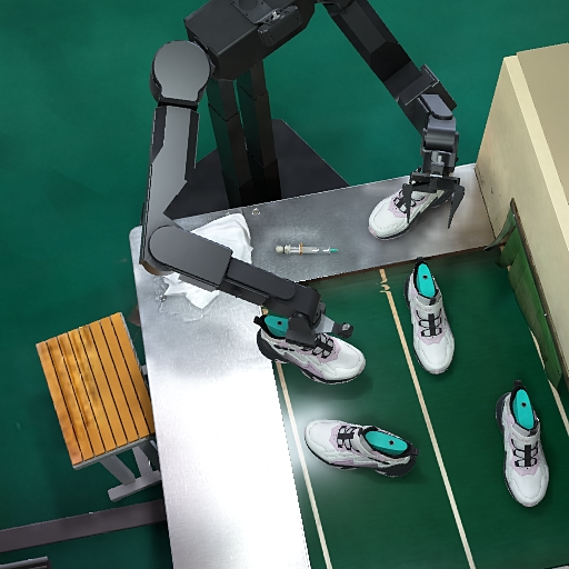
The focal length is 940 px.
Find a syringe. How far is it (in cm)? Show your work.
Pixel: (288, 249)
Endpoints: (276, 251), (329, 247)
Size in pixels = √((329 - 276)² + (251 - 247)²) = 53 px
Physical size ≈ 13.4 cm
Depth = focal length · physical size / size in pixels = 940 · 13.4 / 53 = 237.7 cm
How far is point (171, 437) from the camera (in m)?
2.199
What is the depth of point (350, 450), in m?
2.113
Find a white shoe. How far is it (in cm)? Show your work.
Pixel: (320, 435)
Endpoints: (304, 439), (416, 457)
Size in pixels = √((416 - 304)² + (457 - 439)²) = 113 px
Physical size ≈ 25.8 cm
Depth = focal length · physical size / size in pixels = 940 · 25.8 / 113 = 214.6 cm
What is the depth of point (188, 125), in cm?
190.5
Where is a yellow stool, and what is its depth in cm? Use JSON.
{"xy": [100, 356], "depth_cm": 257.7}
